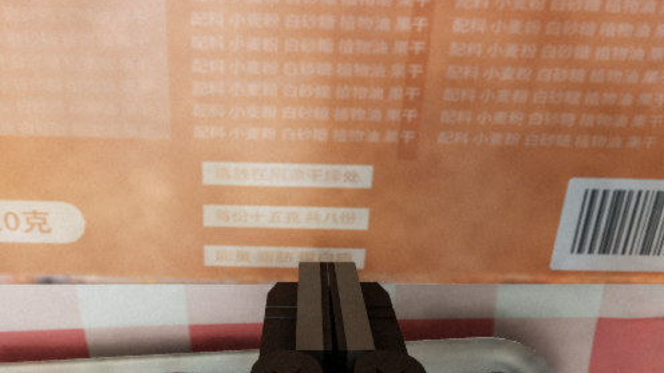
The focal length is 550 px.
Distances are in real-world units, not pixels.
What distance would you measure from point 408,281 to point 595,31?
78 millimetres

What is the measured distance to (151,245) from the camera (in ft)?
0.485

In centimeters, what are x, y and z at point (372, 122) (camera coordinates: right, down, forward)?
(1.0, -1.6, 14.0)

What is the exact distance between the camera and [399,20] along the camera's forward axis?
5.18 inches

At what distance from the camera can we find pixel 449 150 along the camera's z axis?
0.143 m

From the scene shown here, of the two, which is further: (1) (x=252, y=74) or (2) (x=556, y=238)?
(2) (x=556, y=238)

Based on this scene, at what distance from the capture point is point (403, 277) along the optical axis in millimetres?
156

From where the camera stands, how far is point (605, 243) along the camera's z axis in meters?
0.155

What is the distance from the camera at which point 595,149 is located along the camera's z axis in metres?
0.146

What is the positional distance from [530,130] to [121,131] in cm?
10.4

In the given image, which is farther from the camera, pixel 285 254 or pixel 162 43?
pixel 285 254

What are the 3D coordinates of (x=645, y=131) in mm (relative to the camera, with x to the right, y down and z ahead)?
(79, -14, 145)

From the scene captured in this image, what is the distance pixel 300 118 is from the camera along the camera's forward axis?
0.453 feet

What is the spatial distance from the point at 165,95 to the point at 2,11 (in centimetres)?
4.2

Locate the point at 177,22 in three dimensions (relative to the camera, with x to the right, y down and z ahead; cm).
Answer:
(-3.7, -3.9, 12.8)

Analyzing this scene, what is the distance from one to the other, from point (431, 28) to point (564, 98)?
38 millimetres

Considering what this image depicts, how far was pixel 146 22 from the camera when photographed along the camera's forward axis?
0.128m

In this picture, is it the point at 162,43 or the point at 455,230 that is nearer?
the point at 162,43

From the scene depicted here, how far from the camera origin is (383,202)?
0.484 ft

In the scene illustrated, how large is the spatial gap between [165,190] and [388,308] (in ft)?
0.215

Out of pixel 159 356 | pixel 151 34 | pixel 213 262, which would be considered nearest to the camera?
pixel 151 34

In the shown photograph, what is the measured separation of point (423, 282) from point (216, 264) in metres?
0.058

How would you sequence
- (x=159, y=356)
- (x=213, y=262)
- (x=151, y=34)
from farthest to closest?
(x=159, y=356)
(x=213, y=262)
(x=151, y=34)
